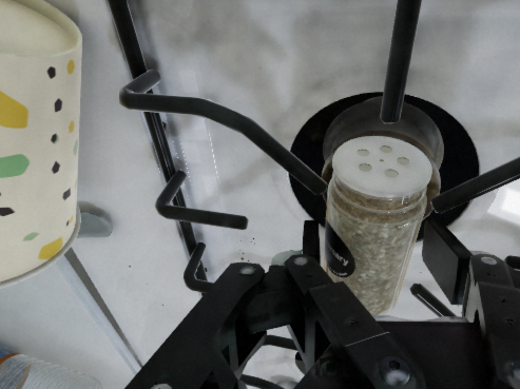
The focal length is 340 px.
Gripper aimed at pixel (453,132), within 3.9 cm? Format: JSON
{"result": false}

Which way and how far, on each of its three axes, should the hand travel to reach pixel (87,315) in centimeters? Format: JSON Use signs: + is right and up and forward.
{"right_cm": -22.1, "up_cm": -12.0, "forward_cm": 9.1}

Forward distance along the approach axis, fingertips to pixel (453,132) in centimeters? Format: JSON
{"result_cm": 6.7}

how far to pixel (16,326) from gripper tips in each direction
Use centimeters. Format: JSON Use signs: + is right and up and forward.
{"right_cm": -32.6, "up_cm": -16.4, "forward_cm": 12.9}

